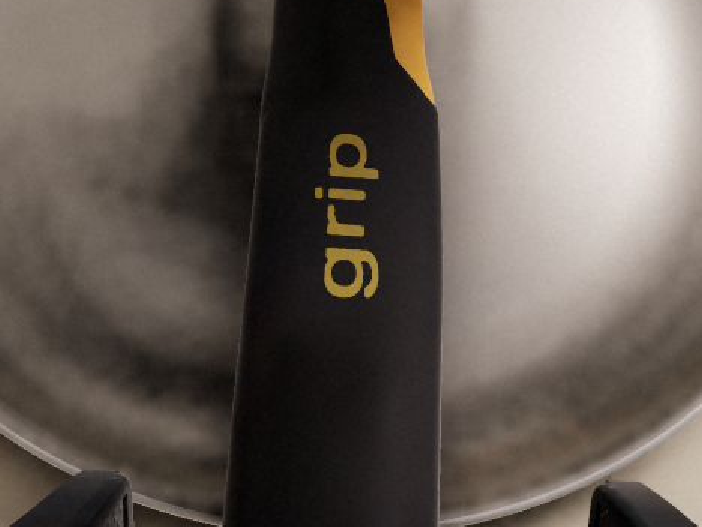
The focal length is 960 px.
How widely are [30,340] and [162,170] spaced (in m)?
0.04

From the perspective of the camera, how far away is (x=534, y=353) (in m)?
0.18

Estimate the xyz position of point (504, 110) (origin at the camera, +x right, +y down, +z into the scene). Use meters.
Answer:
(0.031, -0.031, 0.194)

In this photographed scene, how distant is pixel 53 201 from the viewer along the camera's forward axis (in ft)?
0.60

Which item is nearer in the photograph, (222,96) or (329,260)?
(329,260)

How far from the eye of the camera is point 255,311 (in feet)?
0.47

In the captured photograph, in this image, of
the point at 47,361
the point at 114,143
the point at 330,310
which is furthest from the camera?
the point at 114,143

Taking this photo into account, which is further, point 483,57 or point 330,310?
point 483,57

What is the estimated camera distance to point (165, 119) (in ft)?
0.62

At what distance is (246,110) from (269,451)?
0.08 m

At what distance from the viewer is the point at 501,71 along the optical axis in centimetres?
19.7

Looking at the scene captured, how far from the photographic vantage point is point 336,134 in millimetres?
151

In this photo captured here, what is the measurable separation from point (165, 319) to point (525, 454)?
6.9 cm

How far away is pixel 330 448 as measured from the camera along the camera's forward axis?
0.13 meters

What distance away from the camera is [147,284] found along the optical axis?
0.18m

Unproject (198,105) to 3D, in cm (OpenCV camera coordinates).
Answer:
(-3.0, -3.1, 19.2)

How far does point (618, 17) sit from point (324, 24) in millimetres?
77

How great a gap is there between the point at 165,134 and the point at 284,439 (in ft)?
0.26

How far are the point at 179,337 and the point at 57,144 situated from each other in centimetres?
4.6

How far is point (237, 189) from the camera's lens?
0.19 metres

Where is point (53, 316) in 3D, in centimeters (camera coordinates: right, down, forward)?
(-5.3, 0.9, 17.4)

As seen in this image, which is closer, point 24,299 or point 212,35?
point 24,299

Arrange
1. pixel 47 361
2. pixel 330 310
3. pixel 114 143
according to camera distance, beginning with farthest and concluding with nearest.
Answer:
pixel 114 143, pixel 47 361, pixel 330 310
